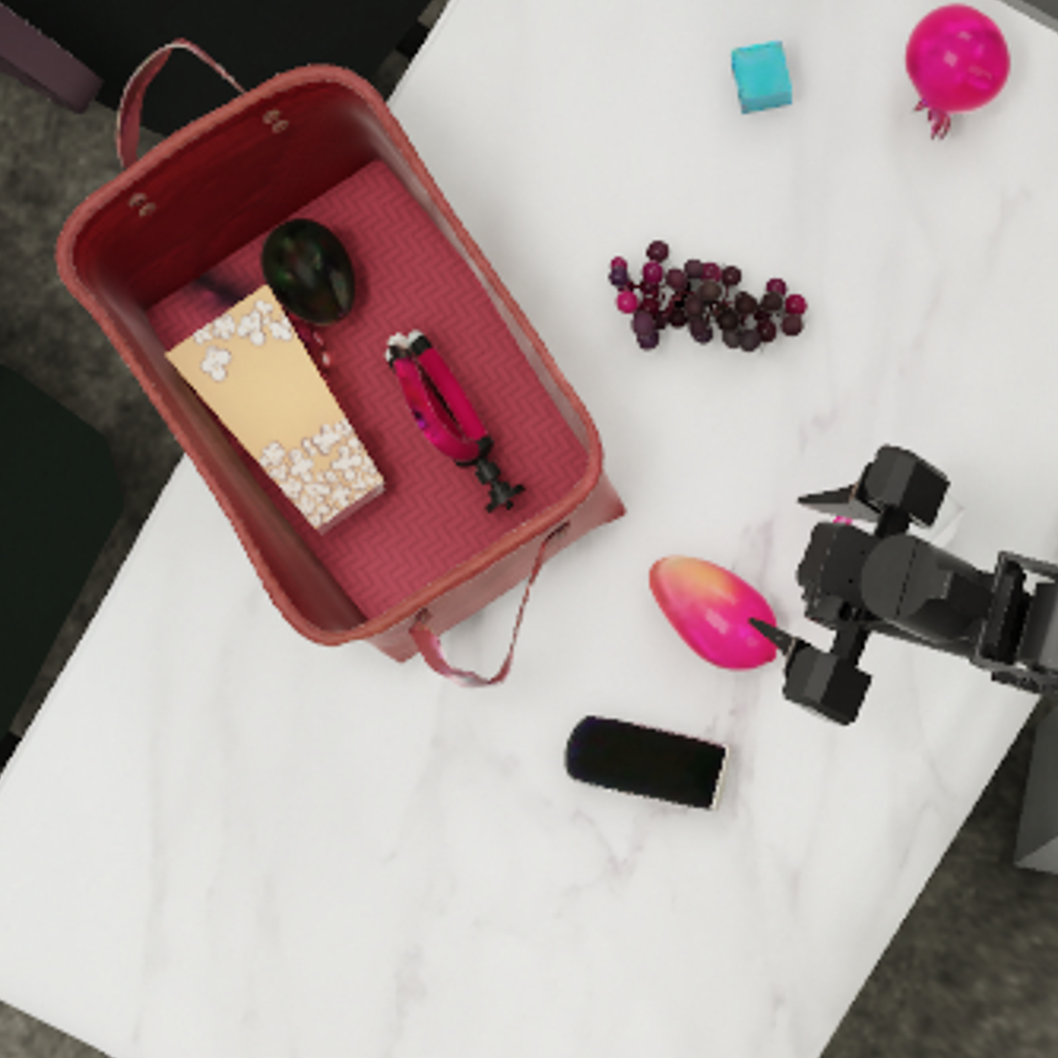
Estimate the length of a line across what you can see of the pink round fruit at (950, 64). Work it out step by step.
Real size ≈ 8.1 cm
Opposite edges: (918, 20), (982, 107)
Size in the image = √((982 − 918)² + (107 − 20)²) = 108 px
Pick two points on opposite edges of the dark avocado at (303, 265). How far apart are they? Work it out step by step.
Real size ≈ 8.7 cm
Opposite edges: (269, 231), (351, 313)
Size in the image = √((351 − 269)² + (313 − 231)²) = 116 px
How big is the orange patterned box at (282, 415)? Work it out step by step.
Real size ≈ 17.7 cm
Opposite edges: (216, 320), (351, 515)
Size in the image = √((351 − 216)² + (515 − 320)²) = 237 px
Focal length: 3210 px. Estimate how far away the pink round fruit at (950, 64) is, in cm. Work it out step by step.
Distance from the camera = focal length × real size / size in the image = 3210 × 8.1 / 108 = 240.8 cm
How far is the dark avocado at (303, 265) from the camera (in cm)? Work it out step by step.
Distance from the camera = focal length × real size / size in the image = 3210 × 8.7 / 116 = 240.7 cm
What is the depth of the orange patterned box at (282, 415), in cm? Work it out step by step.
Distance from the camera = focal length × real size / size in the image = 3210 × 17.7 / 237 = 239.7 cm
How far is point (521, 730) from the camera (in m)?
2.47
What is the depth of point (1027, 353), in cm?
248.9
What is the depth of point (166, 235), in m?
2.43
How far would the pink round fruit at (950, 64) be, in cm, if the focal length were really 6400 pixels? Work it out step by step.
Distance from the camera = focal length × real size / size in the image = 6400 × 8.1 / 108 = 480.0 cm
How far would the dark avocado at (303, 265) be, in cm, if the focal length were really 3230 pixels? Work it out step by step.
Distance from the camera = focal length × real size / size in the image = 3230 × 8.7 / 116 = 242.2 cm
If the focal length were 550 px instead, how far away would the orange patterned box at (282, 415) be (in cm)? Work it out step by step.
Distance from the camera = focal length × real size / size in the image = 550 × 17.7 / 237 = 41.1 cm
